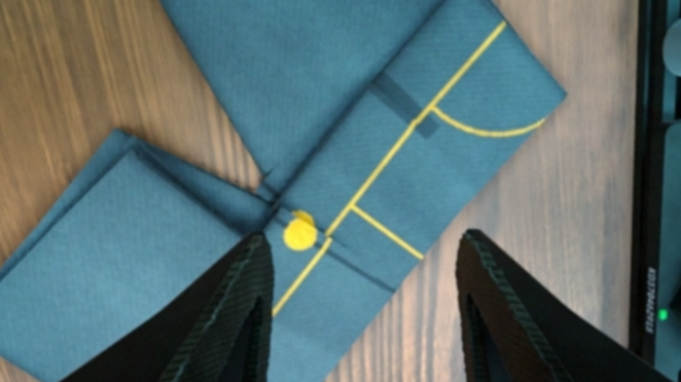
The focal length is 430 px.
Work out how far the point at column 606, row 331 is from the point at column 288, row 91. (Unit: cm) Just the number.

24.2

Estimate depth: the point at column 399, row 170. (Unit: cm) Just the number.

21.8

How long would a straight line from the point at column 499, row 183 to the point at column 274, row 107 be (cm)? Just the number.

12.8

